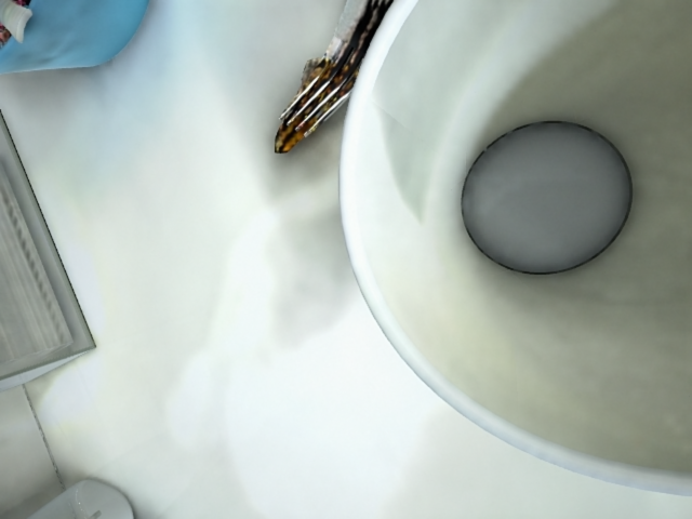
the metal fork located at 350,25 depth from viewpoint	7 in
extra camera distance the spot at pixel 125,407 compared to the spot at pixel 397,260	8 in
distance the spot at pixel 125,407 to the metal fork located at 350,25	12 in
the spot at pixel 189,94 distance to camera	8 in
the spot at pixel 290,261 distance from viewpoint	8 in
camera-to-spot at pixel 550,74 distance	4 in
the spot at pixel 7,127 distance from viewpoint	11 in
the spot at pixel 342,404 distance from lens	8 in
